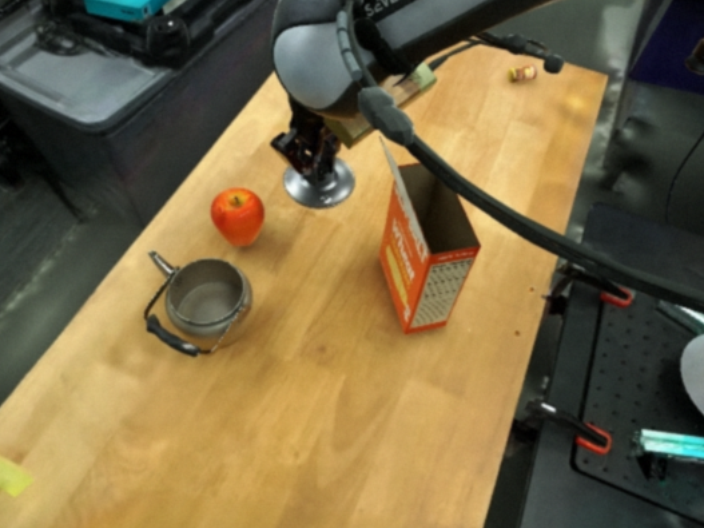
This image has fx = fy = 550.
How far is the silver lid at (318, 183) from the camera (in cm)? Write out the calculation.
Real size: about 9.6 cm
Edges: (289, 196), (352, 169)
Apparent size = sqrt((352 - 289)^2 + (196 - 169)^2) = 69 px
Distance from the camera = focal length * real size / apparent size = 550 * 9.6 / 69 = 76.5 cm
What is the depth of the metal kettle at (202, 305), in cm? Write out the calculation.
Real size: about 13.3 cm
Edges: (149, 302), (253, 309)
Apparent size = sqrt((253 - 149)^2 + (309 - 302)^2) = 104 px
Distance from the camera = focal length * real size / apparent size = 550 * 13.3 / 104 = 70.3 cm
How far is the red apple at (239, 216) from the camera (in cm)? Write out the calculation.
Real size: about 7.9 cm
Edges: (217, 194), (257, 233)
Apparent size = sqrt((257 - 217)^2 + (233 - 194)^2) = 56 px
Distance from the camera = focal length * real size / apparent size = 550 * 7.9 / 56 = 77.6 cm
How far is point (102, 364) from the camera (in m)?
0.720
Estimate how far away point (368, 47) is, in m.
0.350
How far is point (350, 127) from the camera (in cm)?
51.6
